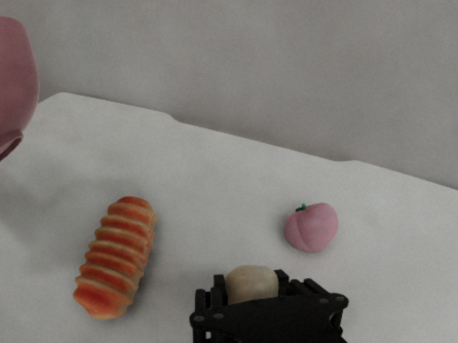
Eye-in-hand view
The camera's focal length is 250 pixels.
vertical offset, wrist-cam image, gripper line to the pink toy peach
1: 3.5 centimetres down
2: 3.5 centimetres up
Answer:
2
Estimate the left/right move needed to align the gripper with the pink toy peach.
1: 8.0 centimetres to the left
2: 8.0 centimetres to the right
Answer:
2
How far to go forward till I'm level with the orange brown striped bread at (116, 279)?
1: 4.7 centimetres
2: 2.2 centimetres
Answer:
2
What's the distance from my viewpoint to the pink toy peach?
1: 5.8 centimetres
2: 9.2 centimetres
3: 23.8 centimetres
4: 14.8 centimetres
Answer:
3
Does the orange brown striped bread sit on the left-hand side of the gripper in this picture?
1: Yes
2: No
Answer:
1
